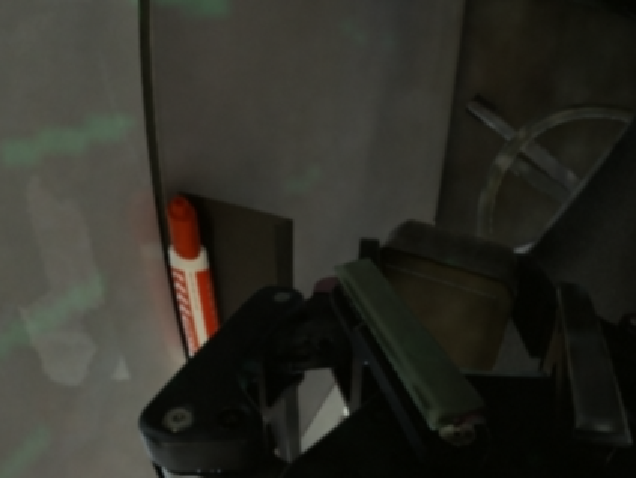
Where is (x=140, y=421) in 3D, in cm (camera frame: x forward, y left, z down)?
(7.5, 3.3, 3.2)

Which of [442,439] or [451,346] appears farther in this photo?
[451,346]

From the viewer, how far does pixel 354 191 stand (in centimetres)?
54.1

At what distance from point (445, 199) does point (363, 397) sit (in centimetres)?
107.7

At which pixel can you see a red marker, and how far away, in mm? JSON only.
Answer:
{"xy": [199, 329], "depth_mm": 281}

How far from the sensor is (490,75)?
945mm

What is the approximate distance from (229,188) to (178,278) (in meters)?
0.08

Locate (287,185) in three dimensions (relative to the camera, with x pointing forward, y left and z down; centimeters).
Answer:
(38.6, 2.6, -4.5)

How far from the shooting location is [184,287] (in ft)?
0.87

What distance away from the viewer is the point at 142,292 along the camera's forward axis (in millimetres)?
251

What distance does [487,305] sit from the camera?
5.55 inches

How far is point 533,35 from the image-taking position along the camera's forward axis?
0.86 meters

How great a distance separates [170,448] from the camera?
2.80 inches

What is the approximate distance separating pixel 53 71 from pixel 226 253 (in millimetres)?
139

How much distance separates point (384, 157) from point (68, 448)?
52.0 centimetres

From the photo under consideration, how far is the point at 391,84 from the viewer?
57.4cm

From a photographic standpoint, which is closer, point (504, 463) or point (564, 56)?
point (504, 463)

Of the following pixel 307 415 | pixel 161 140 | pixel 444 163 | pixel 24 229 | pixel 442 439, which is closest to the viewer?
pixel 442 439
